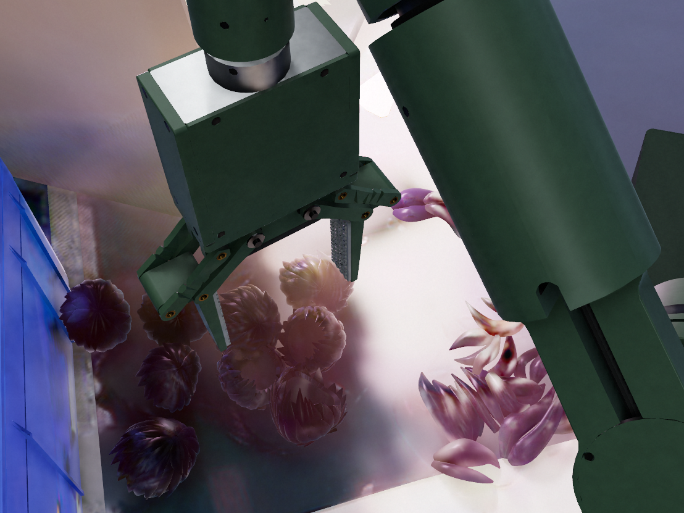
The direct distance between the spiky ball at (302, 336) and pixel (454, 145) works out to 47 cm.
Seen from the camera, the spiky ball at (302, 336) lies at a depth of 73 cm.
Pixel (15, 399) is at a depth of 58 cm.
Given pixel (44, 512) and pixel (454, 145), the farther one from the lens is pixel (44, 512).
The vector from pixel (15, 399) to pixel (556, 405) has a length of 40 cm.
Checking pixel (255, 40) against pixel (556, 405), the farther from the camera turns out to be pixel (556, 405).
In this image, the depth of pixel (631, 344) is roughly 30 cm.
The distance between the lens and pixel (300, 70) is 37 cm.
